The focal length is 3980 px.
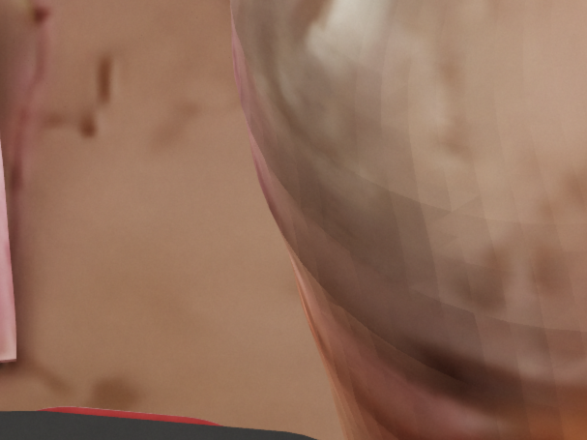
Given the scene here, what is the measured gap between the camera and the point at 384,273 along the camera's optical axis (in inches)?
17.19

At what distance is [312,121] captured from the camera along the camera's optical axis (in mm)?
428

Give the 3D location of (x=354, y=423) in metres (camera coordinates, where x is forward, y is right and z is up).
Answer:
(0.486, 0.007, -0.025)

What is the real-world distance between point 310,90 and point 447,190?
18 millimetres

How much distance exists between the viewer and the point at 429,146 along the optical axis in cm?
42.1

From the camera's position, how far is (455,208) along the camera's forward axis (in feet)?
1.39

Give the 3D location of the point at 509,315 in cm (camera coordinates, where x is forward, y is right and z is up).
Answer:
(43.3, 2.3, -1.0)

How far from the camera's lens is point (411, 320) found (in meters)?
0.44

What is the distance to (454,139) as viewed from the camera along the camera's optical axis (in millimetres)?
420

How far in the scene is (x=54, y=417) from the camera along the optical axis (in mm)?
427

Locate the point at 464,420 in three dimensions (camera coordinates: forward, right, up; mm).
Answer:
(456, 20, -23)

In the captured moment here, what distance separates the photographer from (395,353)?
0.45 meters

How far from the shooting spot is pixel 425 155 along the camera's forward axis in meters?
0.42
